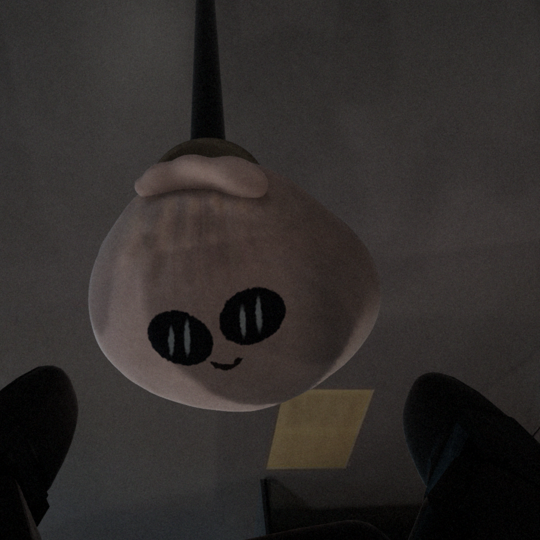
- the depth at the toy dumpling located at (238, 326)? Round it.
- Approximately 15 centimetres.
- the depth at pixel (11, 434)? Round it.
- Approximately 12 centimetres.
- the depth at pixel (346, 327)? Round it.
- Approximately 16 centimetres.
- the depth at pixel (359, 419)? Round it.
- Approximately 185 centimetres.
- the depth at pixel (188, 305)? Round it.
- Approximately 15 centimetres.
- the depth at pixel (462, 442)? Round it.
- Approximately 12 centimetres.
